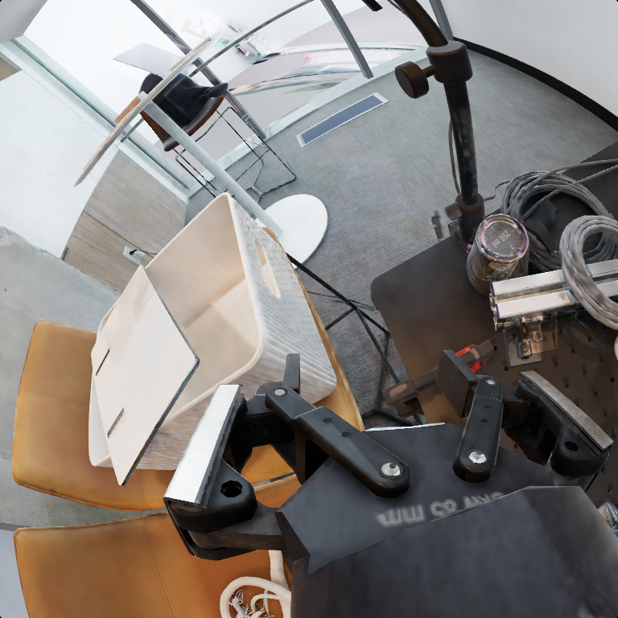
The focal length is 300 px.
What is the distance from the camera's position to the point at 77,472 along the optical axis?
0.348 m

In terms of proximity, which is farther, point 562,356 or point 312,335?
point 312,335

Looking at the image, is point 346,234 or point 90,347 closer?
point 90,347

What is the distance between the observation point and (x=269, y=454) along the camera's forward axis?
0.352 metres

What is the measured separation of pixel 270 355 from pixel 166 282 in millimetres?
334

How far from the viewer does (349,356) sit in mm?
1175

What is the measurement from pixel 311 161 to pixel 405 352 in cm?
187.5

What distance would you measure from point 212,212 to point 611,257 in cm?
54.2

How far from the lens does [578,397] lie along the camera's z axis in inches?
7.99

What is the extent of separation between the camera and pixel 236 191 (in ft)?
4.517

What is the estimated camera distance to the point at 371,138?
1.675 meters

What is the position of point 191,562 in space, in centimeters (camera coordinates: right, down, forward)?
(-19.9, 42.9, 35.4)

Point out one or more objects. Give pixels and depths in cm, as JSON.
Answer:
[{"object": "white rope", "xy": [240, 582], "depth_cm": 28.9}, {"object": "cord", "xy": [529, 187], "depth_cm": 29.8}, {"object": "white board lid", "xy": [151, 338], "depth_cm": 32.9}, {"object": "cup", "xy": [484, 259], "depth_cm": 25.3}, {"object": "leather stool", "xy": [211, 104], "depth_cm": 138.2}, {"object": "round table", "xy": [282, 218], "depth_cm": 173.1}]

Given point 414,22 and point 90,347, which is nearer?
point 414,22

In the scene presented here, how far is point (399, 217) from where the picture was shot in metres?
1.324

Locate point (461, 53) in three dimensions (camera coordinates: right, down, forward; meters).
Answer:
(0.106, -0.178, 0.136)

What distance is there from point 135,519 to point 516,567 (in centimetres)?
60.3

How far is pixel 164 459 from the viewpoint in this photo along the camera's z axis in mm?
377
